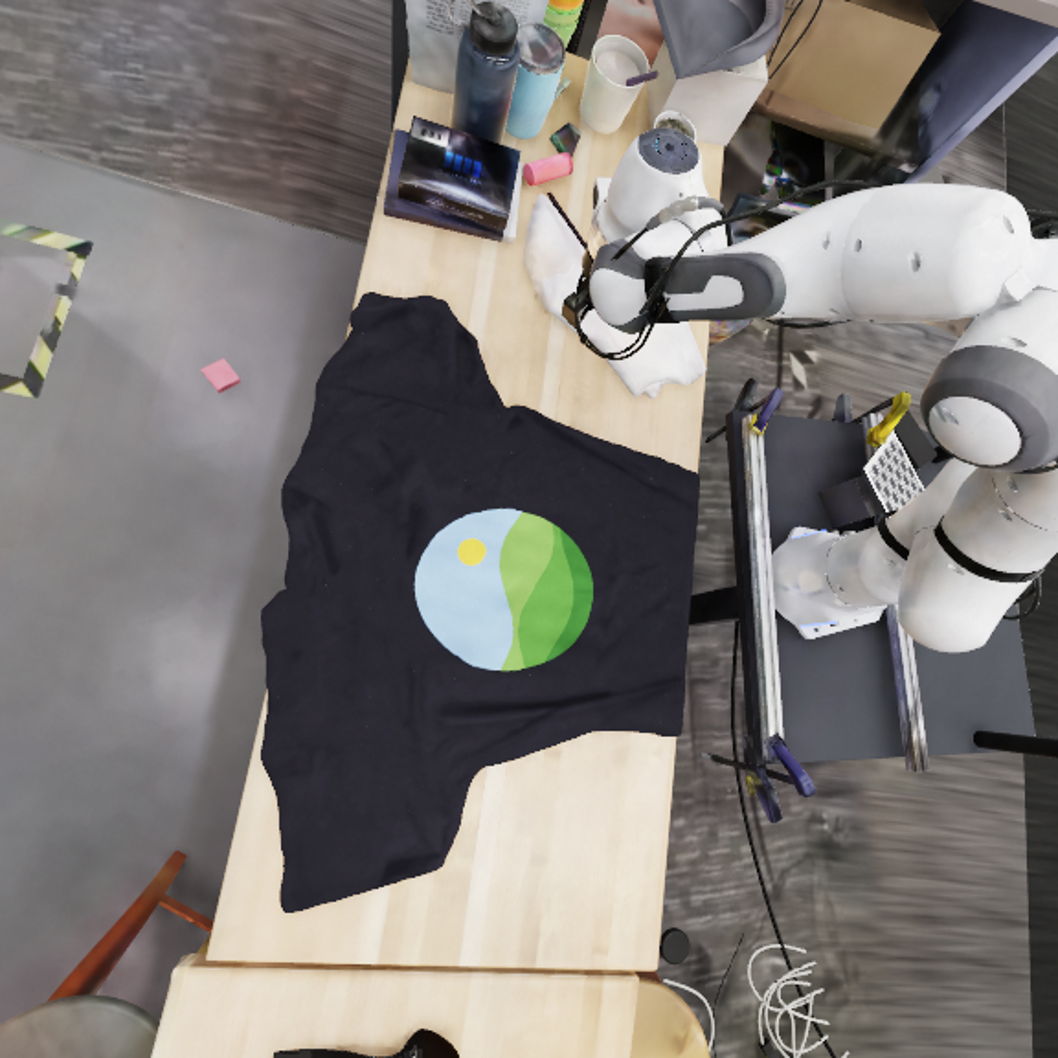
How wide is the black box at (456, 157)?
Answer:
17.5 cm
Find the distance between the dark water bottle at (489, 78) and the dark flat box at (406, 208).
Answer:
22.4 cm
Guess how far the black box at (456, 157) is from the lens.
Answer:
104.2 cm
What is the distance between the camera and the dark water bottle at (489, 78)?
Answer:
96.5 cm
